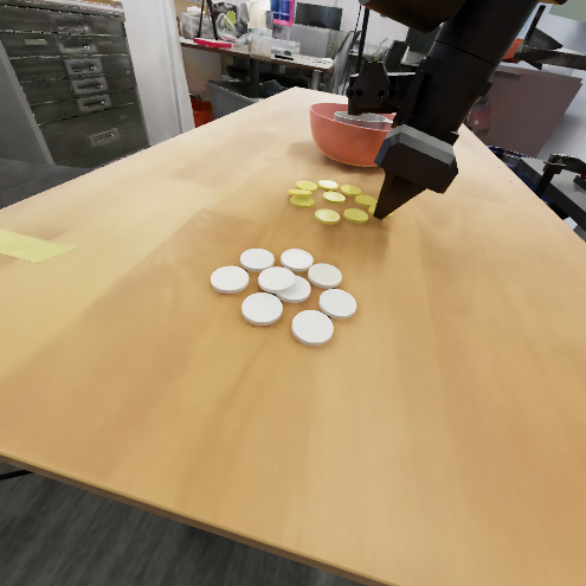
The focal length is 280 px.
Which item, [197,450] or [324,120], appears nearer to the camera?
[197,450]

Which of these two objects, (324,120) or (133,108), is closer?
(324,120)

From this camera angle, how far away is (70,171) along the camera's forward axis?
859 mm

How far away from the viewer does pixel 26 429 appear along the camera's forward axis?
140mm

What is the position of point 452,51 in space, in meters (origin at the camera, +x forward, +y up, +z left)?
(0.202, 0.190, -0.126)

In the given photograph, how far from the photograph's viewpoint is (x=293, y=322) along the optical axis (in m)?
0.193

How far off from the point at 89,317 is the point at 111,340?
2.6cm

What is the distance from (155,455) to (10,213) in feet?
0.856

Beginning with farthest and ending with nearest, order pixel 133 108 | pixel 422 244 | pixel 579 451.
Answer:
pixel 133 108
pixel 422 244
pixel 579 451

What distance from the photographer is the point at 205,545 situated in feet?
2.274

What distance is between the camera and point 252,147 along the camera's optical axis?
454 millimetres

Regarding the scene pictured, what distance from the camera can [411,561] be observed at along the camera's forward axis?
0.385 feet

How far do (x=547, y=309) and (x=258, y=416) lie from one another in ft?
0.848

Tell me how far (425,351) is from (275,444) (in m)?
0.116

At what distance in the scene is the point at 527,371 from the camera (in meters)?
0.187

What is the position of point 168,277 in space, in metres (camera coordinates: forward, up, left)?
(0.219, 0.013, 0.092)

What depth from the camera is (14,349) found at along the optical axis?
0.167m
